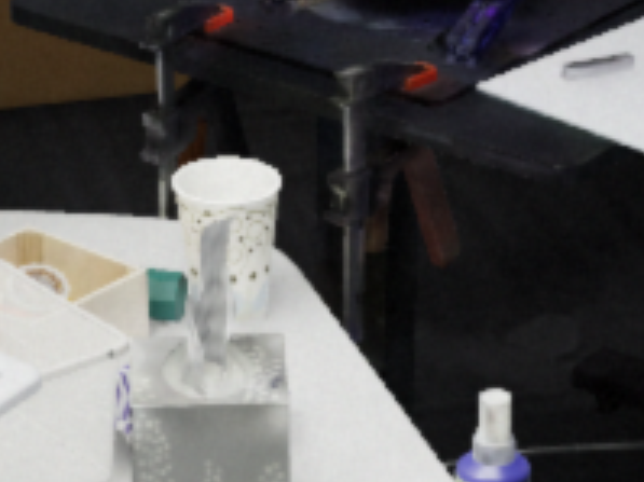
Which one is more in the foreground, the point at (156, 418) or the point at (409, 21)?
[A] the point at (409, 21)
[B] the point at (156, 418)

B

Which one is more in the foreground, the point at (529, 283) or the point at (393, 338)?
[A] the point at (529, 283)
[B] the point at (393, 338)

B

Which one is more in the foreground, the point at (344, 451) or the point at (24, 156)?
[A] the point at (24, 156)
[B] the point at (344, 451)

B

